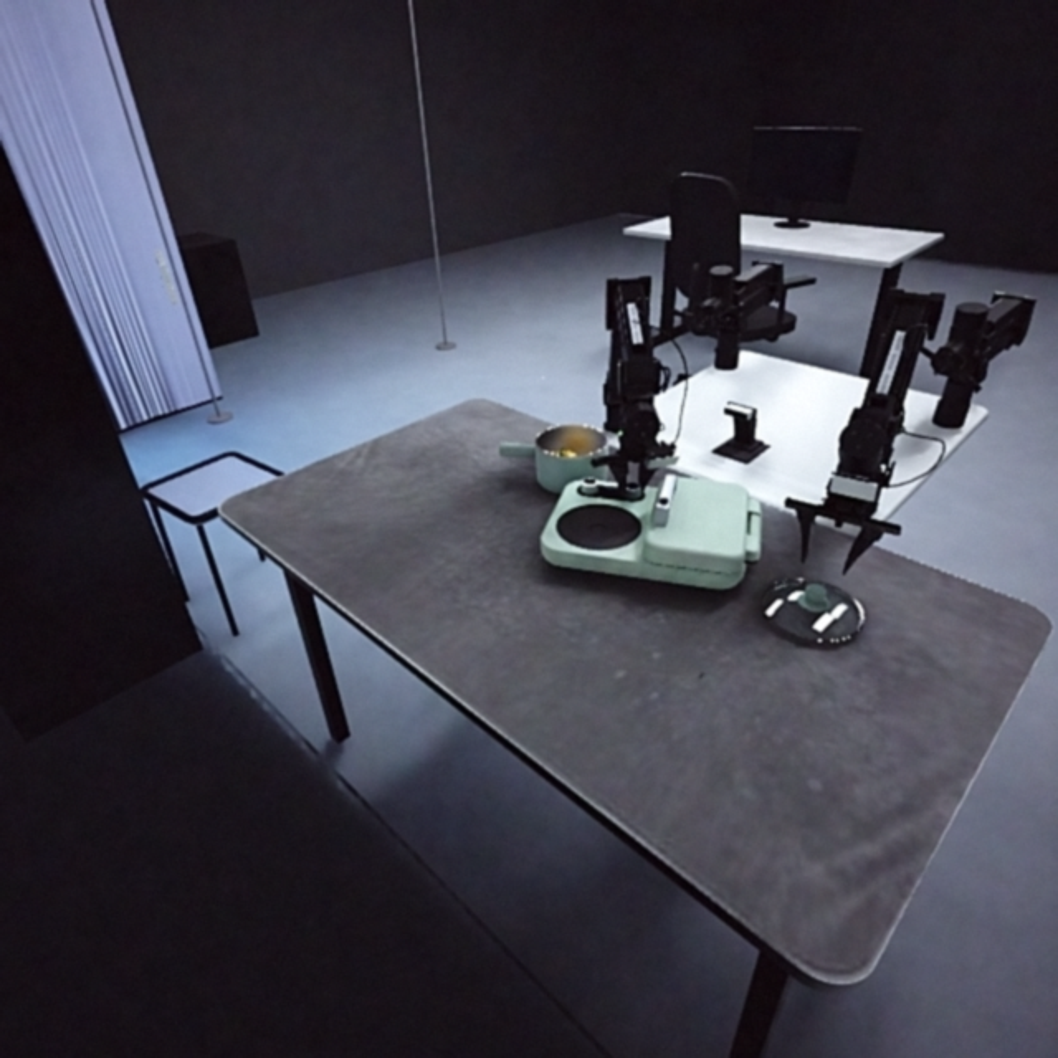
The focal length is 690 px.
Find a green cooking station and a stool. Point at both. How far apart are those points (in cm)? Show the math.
Green cooking station: at (711, 524), depth ≈ 119.9 cm
Stool: at (217, 483), depth ≈ 221.0 cm
Gap in the image plane ≈ 131.9 cm
Depth gap = 221.0 - 119.9 = 101.1 cm
Total distance = √(gap in the image plane² + depth gap²) = √(131.9² + 101.1²) = 166.2 cm
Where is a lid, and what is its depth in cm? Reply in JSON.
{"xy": [834, 609], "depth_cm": 110.3}
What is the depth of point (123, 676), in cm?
205.8
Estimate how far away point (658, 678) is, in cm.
102.3
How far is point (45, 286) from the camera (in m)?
1.58
